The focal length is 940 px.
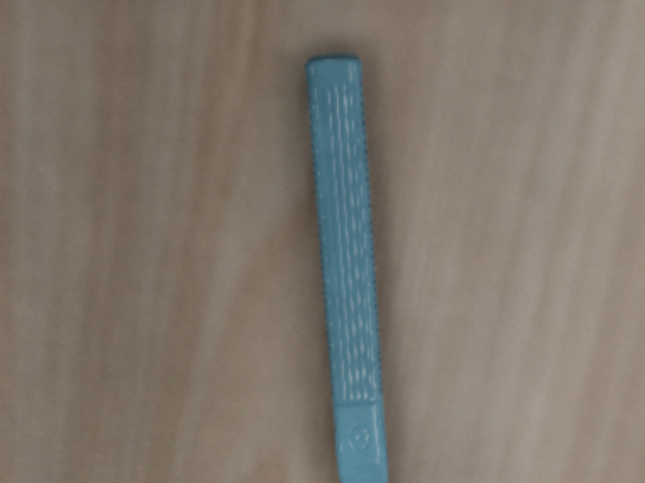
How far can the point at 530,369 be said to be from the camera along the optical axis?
22.3 centimetres

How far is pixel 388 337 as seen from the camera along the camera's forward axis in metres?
0.22

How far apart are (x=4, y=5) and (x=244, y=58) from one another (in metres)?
0.05

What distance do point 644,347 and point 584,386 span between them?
17 millimetres

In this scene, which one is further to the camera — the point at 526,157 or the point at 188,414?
the point at 188,414

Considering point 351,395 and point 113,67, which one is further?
point 351,395

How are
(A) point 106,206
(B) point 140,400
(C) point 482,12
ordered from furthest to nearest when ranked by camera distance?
(B) point 140,400, (A) point 106,206, (C) point 482,12

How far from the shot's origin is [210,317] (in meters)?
0.22

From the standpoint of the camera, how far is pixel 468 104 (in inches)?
7.76

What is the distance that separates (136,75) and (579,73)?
0.303 ft

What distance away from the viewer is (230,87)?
198 millimetres

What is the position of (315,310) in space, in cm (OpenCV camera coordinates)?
(-0.2, 1.6, 21.9)

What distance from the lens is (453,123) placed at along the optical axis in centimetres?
19.9

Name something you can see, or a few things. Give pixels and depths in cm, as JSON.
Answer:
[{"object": "blue toothbrush", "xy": [332, 75], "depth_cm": 18.9}]

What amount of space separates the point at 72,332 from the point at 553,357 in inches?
4.49

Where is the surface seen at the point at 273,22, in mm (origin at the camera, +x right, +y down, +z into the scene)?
(-10, -44, 192)

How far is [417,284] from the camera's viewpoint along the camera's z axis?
0.21 meters

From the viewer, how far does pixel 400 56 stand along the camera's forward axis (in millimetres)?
194
